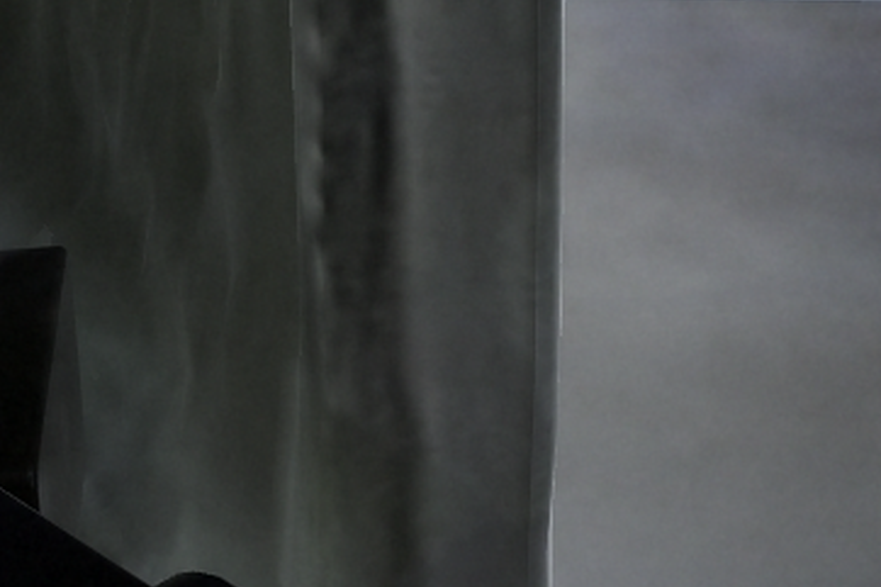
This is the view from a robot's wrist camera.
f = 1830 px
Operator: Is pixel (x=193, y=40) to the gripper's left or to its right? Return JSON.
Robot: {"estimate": "left"}
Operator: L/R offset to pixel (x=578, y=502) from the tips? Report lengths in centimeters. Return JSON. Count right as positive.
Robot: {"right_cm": 7.1}
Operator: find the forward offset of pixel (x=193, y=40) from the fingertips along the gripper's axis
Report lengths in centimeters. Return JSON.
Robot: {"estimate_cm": 17.9}
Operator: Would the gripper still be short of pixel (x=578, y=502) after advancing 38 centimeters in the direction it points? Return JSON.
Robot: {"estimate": false}
